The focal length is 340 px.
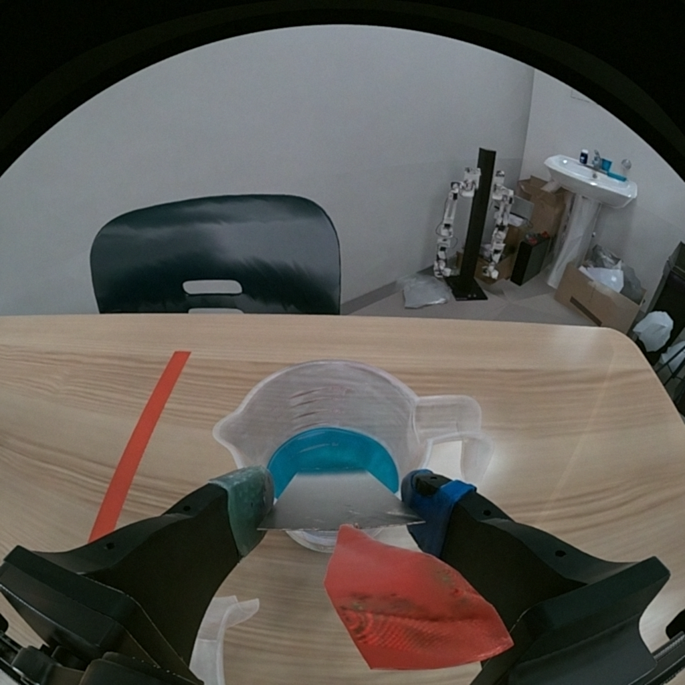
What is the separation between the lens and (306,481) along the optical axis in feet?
0.531

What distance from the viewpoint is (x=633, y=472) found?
199mm

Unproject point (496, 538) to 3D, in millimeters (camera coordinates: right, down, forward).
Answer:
(34, 43, 60)

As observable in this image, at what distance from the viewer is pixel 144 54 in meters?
0.010

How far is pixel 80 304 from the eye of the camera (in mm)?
798

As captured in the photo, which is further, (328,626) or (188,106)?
(188,106)

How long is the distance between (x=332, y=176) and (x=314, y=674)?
49.74 inches

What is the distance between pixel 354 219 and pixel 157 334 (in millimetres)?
1098

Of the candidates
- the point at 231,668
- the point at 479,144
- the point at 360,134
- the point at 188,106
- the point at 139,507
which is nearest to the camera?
the point at 231,668

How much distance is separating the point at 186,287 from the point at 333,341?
86.8 cm

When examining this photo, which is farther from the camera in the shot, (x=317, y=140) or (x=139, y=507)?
(x=317, y=140)

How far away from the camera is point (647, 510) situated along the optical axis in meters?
0.171

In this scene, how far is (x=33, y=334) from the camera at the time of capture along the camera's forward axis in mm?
347

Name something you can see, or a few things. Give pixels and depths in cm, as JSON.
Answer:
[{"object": "grey metal plate", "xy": [435, 609], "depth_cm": 3.1}]

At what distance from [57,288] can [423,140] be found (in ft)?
4.832

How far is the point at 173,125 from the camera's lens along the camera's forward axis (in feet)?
2.313

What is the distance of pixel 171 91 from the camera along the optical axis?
64.1 centimetres

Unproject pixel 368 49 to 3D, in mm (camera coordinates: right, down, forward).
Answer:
(92, -1022, 865)
